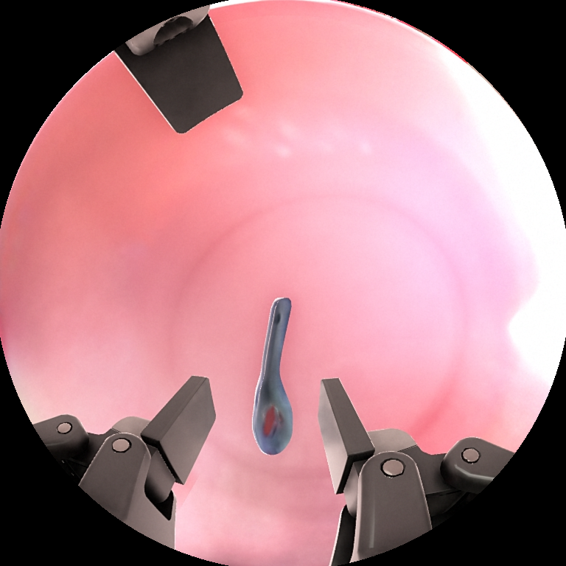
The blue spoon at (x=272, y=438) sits 112 mm from the camera.
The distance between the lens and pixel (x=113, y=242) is 60 mm.
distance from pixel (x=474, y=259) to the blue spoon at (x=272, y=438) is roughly 195 mm
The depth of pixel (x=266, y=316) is 121 mm.
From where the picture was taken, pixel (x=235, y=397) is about 123 mm away.
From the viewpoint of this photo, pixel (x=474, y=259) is 95 mm away.
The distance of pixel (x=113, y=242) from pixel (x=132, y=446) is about 74 mm.
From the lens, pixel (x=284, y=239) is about 119 mm away.
